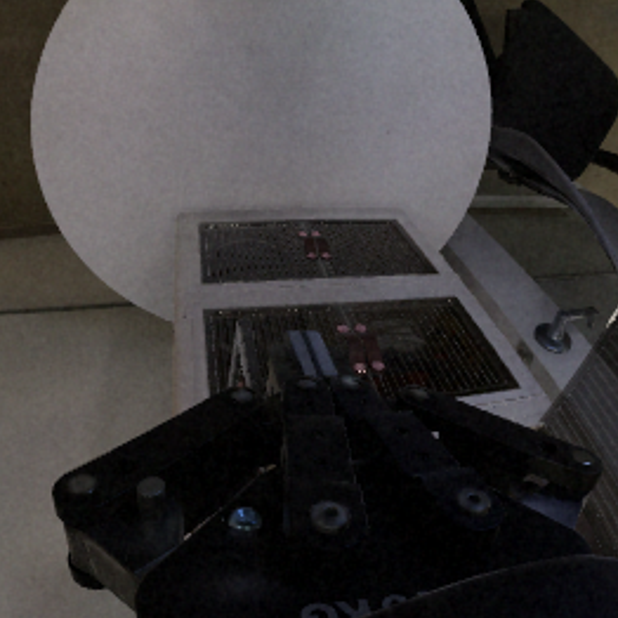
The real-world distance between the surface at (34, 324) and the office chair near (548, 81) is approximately 153.1 cm.
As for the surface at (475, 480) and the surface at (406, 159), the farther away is the surface at (406, 159).
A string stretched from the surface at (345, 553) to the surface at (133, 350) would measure 105.4 cm.
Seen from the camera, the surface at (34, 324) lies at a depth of 107.2 cm.
